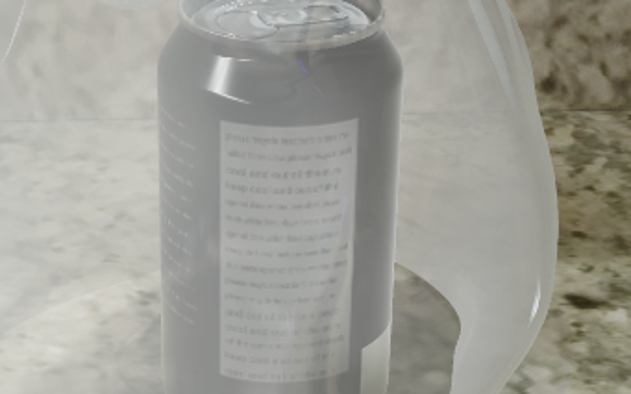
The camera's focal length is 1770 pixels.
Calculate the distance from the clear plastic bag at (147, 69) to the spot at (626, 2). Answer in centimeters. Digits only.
35.3

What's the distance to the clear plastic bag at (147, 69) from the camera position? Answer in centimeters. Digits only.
39.4

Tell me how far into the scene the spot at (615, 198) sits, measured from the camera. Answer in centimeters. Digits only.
64.9

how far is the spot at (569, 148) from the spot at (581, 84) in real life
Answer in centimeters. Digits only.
4.1

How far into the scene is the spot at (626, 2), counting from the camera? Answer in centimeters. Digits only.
70.4

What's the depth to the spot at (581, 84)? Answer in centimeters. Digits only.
71.8

